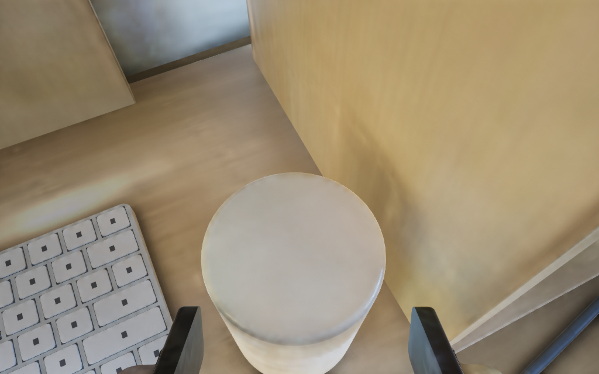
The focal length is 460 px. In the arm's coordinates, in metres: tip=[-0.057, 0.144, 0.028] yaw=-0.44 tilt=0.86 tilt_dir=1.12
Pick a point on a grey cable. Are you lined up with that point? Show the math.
Grey cable: pixel (562, 338)
Spot straight below the gripper: (304, 349)
Offset right in the picture: about 0.141 m
Offset up in the picture: about 0.008 m
Picture right, in the arm's axes = (cos(yaw), sin(yaw)) = (cos(-0.44), sin(-0.44)) = (0.905, -0.426)
Picture up, in the arm's axes = (-sin(yaw), cos(yaw)) = (0.426, 0.905)
Move = offset right * picture right + offset up * picture up = 0.141 * (0.905, -0.426) + 0.008 * (0.426, 0.905) = (0.131, -0.053) m
Goal = tip + move = (-0.057, 0.144) + (0.131, -0.053) = (0.074, 0.091) m
Length of the move = sqrt(0.131^2 + (-0.053)^2) = 0.141 m
Lined up (within 0.02 m)? 0.141 >= 0.02, so no
